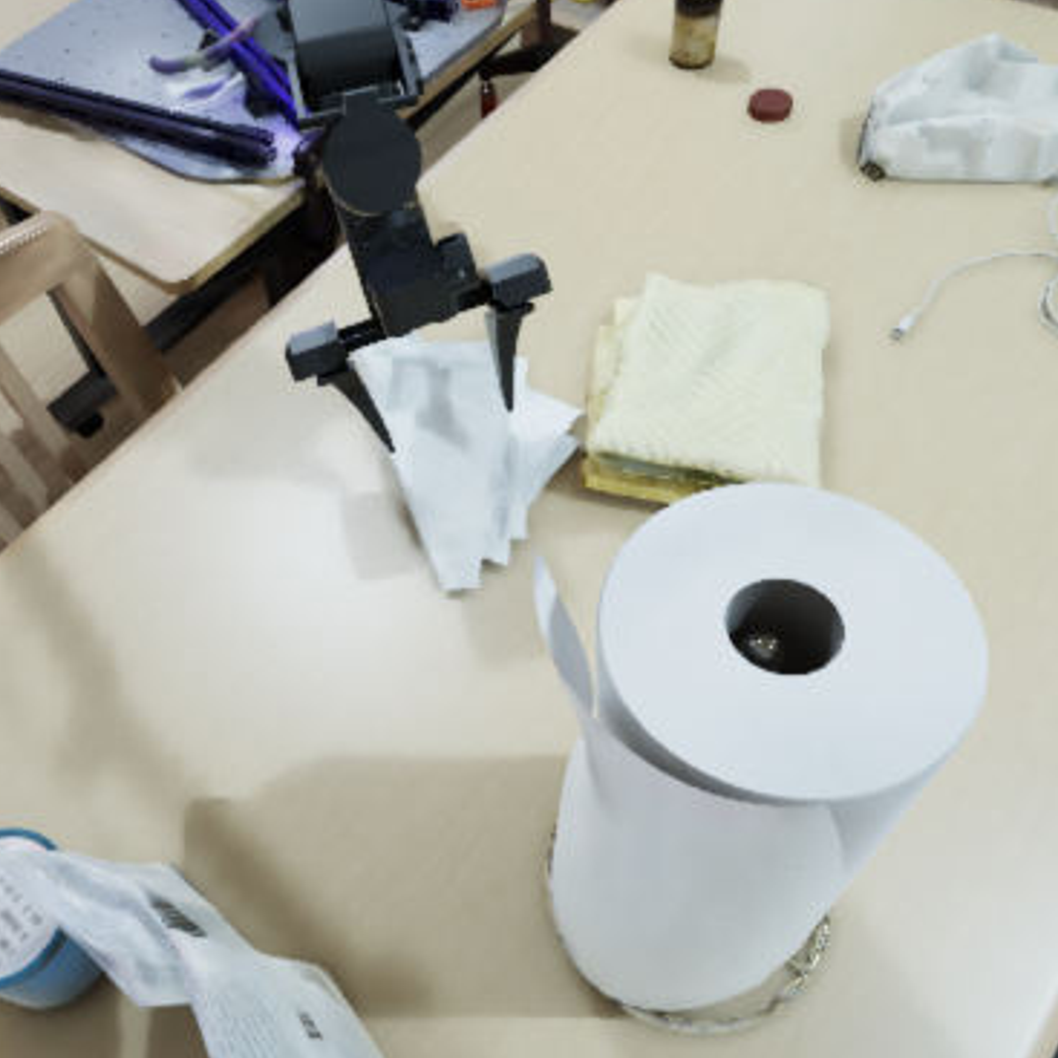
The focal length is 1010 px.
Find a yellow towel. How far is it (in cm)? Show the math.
Position in the image: (713, 350)
Endpoints: (585, 382), (821, 395)
Size in pixels = sqrt((821 - 585)**2 + (395 - 382)**2) = 236 px
Physical size ~ 17.7 cm
Distance from the camera = focal length * physical size / size in pixels = 1010 * 17.7 / 236 = 75.8 cm
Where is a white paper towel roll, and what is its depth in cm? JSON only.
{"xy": [704, 843], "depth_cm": 37.6}
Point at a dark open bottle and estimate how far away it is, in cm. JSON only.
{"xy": [704, 1], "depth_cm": 96.1}
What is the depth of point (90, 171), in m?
1.055
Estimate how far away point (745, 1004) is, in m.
0.567
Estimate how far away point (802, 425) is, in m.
0.721
